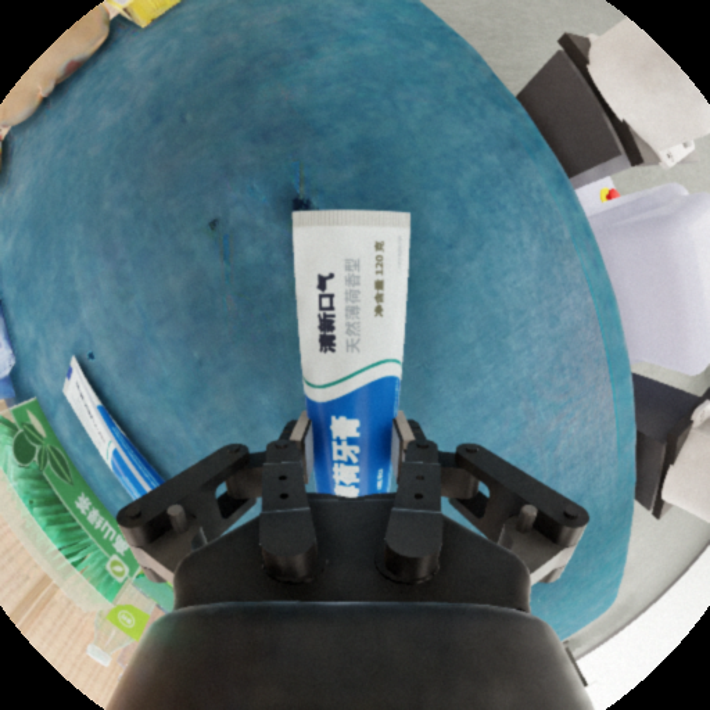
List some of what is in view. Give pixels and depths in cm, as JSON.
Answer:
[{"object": "toothpaste tube", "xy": [368, 279], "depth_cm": 13.4}]

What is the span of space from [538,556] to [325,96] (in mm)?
281

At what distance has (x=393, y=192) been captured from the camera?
18.3cm

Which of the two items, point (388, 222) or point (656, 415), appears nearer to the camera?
point (388, 222)

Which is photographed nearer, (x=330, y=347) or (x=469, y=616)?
(x=469, y=616)

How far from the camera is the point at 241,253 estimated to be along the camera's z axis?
0.190 meters

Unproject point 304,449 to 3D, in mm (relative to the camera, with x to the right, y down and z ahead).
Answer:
(-21, 39, 118)

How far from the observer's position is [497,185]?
0.181 metres

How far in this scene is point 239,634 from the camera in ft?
0.062

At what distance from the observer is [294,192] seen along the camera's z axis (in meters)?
0.182

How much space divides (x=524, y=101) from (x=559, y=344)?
0.340 m

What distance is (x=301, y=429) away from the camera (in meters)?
0.128

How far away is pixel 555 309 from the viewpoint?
0.199 metres

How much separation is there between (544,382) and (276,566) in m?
0.236

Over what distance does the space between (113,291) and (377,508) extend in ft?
0.852

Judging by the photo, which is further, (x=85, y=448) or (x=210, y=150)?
(x=85, y=448)

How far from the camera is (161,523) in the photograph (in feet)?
0.204

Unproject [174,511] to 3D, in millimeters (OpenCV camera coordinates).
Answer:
(-50, 43, 65)
